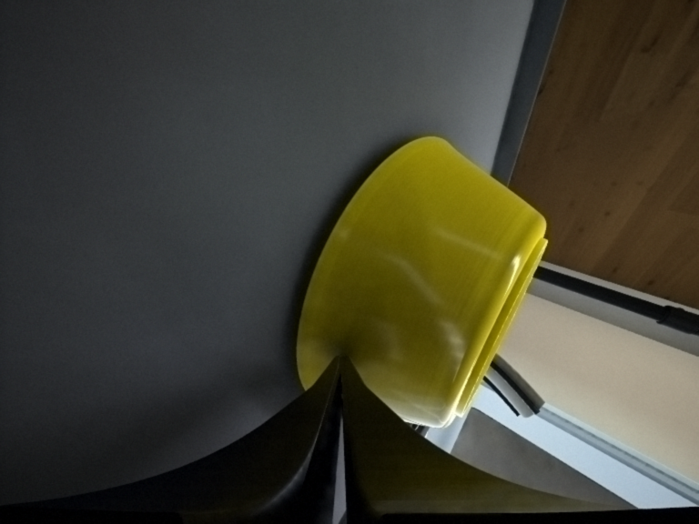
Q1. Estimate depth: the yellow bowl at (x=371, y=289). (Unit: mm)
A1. The camera is 111 millimeters from the yellow bowl at (x=371, y=289).

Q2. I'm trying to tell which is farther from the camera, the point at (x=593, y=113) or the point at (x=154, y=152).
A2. The point at (x=593, y=113) is more distant.

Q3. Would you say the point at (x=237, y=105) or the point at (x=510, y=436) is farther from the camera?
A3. I think the point at (x=510, y=436).

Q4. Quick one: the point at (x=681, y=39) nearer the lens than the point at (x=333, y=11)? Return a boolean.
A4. False

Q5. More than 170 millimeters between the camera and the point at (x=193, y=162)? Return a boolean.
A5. False

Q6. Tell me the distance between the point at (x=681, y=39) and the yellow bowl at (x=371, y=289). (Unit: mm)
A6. Best guess: 1901 millimeters.

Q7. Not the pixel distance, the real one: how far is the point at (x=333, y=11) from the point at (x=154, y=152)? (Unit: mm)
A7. They're about 67 millimeters apart.

